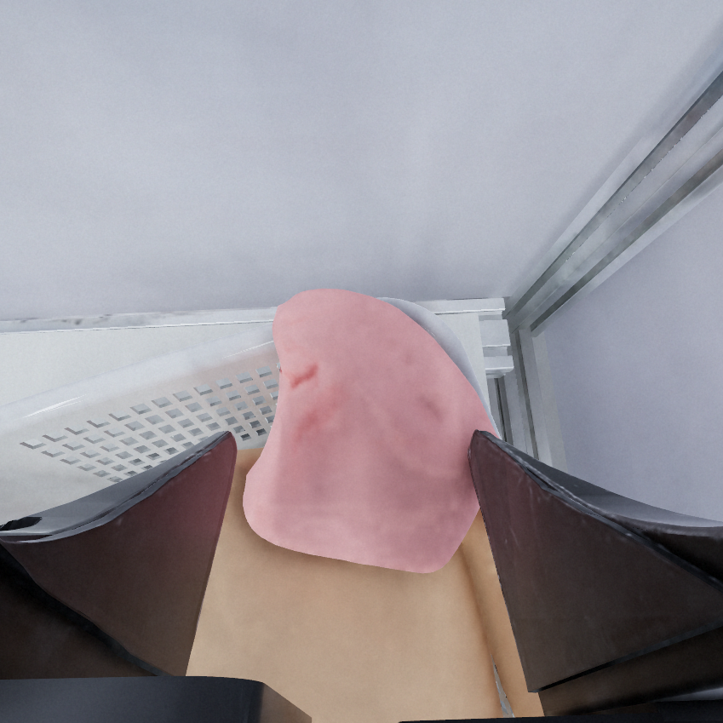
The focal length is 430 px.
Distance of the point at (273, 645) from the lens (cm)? 17.5
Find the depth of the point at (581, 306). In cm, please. 32.1
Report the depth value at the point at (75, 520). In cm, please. 7.2
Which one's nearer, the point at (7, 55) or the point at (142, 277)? point at (7, 55)
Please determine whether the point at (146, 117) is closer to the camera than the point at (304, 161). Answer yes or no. yes
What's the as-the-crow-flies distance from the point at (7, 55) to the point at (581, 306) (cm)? 34.0
